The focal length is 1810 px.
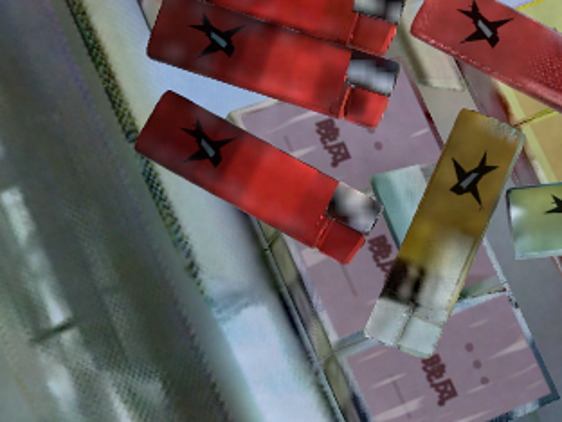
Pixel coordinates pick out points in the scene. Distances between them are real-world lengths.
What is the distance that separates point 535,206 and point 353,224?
0.058 meters

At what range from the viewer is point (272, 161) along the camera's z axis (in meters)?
0.581

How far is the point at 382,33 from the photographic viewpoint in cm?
58.6

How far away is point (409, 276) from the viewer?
1.878 ft

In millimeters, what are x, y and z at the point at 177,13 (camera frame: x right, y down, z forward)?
(-34, -64, 590)

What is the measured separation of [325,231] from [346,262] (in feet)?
0.039

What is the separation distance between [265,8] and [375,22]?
0.036 metres

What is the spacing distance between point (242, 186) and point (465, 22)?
90mm

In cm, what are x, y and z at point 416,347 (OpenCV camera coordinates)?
(4.3, 4.3, 56.9)

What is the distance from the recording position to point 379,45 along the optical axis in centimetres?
58.5

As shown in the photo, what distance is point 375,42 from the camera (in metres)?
0.585

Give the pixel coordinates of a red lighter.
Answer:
[269, 177]

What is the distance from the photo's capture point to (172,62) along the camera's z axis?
590mm

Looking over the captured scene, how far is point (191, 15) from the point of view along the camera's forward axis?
58.9 cm

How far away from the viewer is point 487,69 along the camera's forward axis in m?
0.583
